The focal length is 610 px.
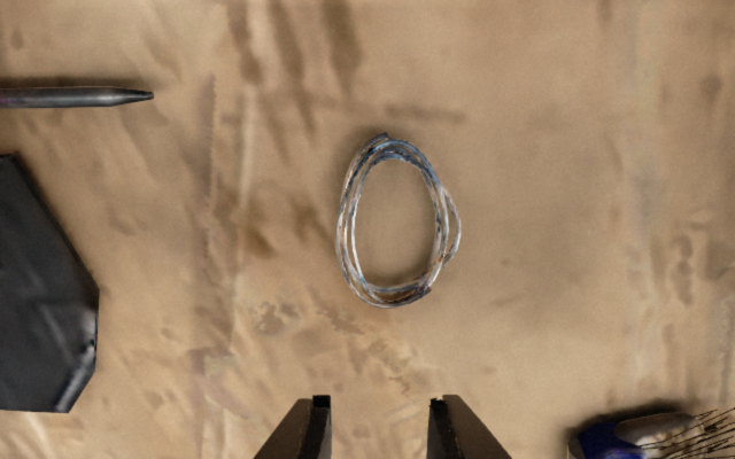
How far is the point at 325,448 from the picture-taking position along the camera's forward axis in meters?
0.085

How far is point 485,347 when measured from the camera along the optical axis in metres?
0.169

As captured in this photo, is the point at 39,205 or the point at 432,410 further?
the point at 39,205

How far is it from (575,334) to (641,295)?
2.0 cm

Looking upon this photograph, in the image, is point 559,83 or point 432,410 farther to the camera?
point 559,83

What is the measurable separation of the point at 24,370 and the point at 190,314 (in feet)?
0.165

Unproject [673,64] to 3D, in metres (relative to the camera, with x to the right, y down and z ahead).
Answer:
(0.066, -0.036, 0.131)

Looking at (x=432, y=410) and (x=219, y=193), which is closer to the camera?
(x=432, y=410)

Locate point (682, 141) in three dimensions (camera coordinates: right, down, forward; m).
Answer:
(0.073, -0.020, 0.140)

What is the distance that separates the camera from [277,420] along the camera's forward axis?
7.22 inches

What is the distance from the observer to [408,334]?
0.549 feet

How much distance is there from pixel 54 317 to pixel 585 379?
148 millimetres

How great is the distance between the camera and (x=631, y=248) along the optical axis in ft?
0.504

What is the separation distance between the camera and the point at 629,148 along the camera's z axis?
5.54 inches

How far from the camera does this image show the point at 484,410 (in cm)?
18.1

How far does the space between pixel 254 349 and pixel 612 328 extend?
9.9cm

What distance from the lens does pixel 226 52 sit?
0.130m

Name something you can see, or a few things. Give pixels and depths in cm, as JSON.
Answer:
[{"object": "wire brush", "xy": [636, 436], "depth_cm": 17.2}]
